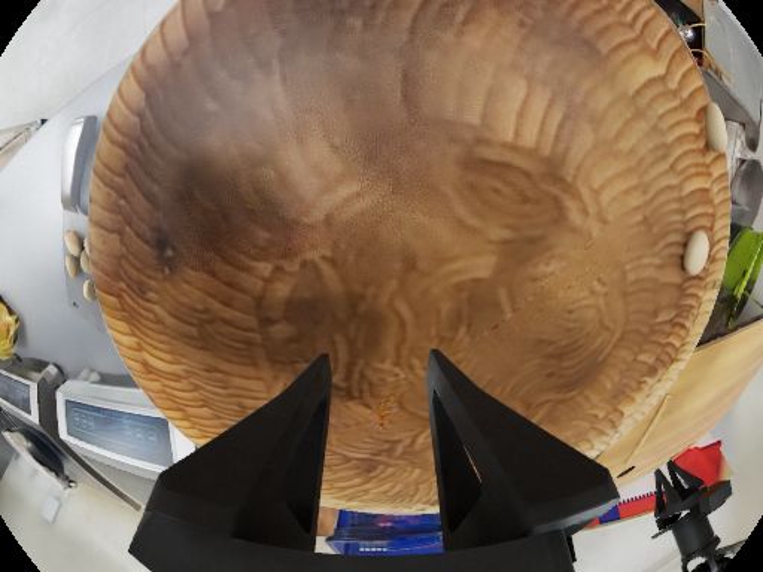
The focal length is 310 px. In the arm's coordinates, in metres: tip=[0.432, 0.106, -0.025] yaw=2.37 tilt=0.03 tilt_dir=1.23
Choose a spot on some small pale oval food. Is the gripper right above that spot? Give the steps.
Small pale oval food: at (690, 259)
Going straight down, the gripper lands at: (377, 304)
Offset right in the image ≈ 0.196 m
Offset up in the image ≈ 0.035 m
Image right, in the arm's axes = (cos(yaw), sin(yaw)) = (cos(2.37), sin(2.37)) = (-0.717, 0.697)
Image up, in the arm's axes = (-sin(yaw), cos(yaw)) = (-0.697, -0.717)
Move = offset right × image right + offset up × image up = 0.196 × (-0.717, 0.697) + 0.035 × (-0.697, -0.717) = (-0.165, 0.112) m
Target = tip + move = (0.432, 0.106) + (-0.165, 0.112) = (0.267, 0.218) m
Distance to move = √((-0.165)² + 0.112²) = 0.199 m
Lined up (within 0.02 m)? 0.199 ≥ 0.02, so no
